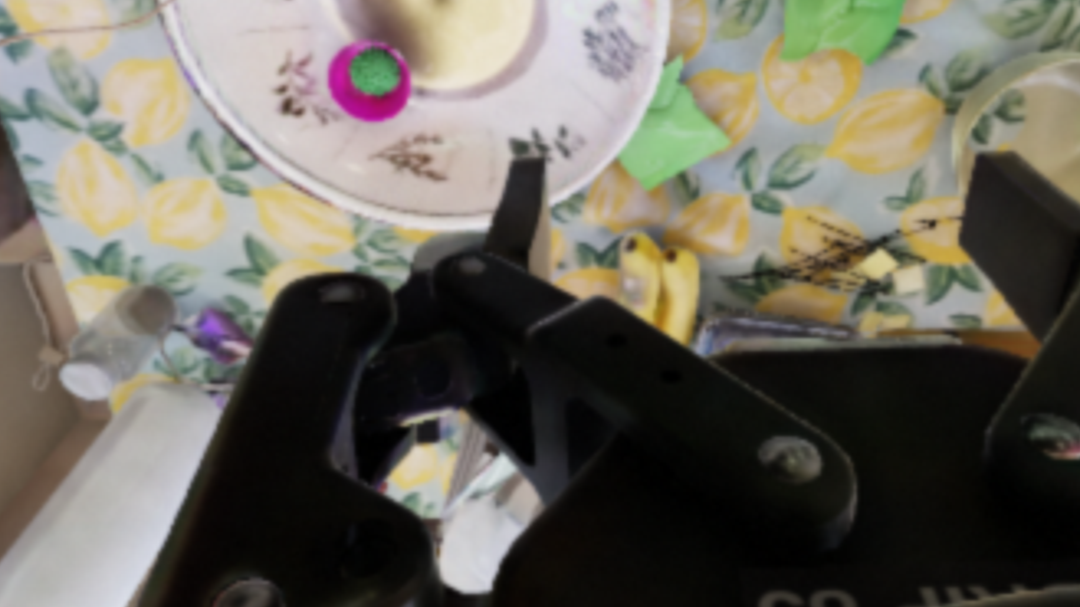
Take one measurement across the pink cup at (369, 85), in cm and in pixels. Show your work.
Real size ≈ 6.1 cm
Edge pixels: (369, 39), (369, 121)
Size in pixels = 121 − 39 = 82 px
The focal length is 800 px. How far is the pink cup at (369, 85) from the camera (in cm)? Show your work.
Distance = focal length × real size ÷ size in pixels = 800 × 6.1 ÷ 82 = 59.5 cm
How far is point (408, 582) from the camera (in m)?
0.07
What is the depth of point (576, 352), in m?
0.09
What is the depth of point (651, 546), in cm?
7.4
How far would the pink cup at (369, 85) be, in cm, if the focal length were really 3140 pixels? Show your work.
Distance = focal length × real size ÷ size in pixels = 3140 × 6.1 ÷ 82 = 233.6 cm
